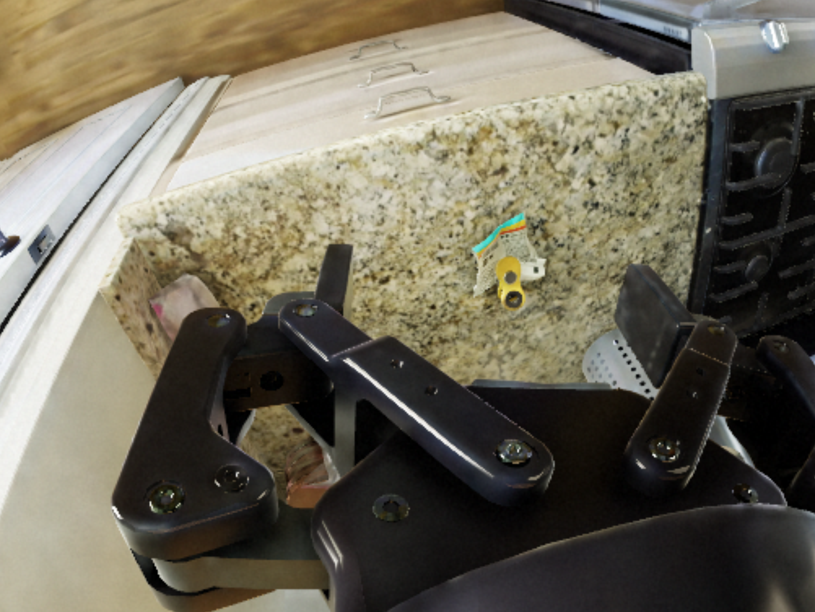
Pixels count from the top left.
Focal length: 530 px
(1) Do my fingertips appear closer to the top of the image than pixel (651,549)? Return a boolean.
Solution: True.
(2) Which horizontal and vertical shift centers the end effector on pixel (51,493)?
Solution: The offset is 12.1 inches left and 9.7 inches down.
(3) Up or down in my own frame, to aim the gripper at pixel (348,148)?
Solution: In the gripper's own frame, pointing straight at pixel (348,148) requires the gripper to move down.
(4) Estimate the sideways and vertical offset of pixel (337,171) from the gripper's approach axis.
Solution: The sideways and vertical offset from the gripper's axis to pixel (337,171) is 3.9 inches left and 3.4 inches down.
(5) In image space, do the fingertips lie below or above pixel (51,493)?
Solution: In the photo, the fingertips are above pixel (51,493).
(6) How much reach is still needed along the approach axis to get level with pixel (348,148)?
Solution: Roughly 16.4 inches ahead of the tips.
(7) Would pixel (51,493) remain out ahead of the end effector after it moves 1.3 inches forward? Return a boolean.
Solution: True
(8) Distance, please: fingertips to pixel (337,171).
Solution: It measures 17.1 inches.
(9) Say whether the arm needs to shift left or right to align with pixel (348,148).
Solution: I'm going with left.
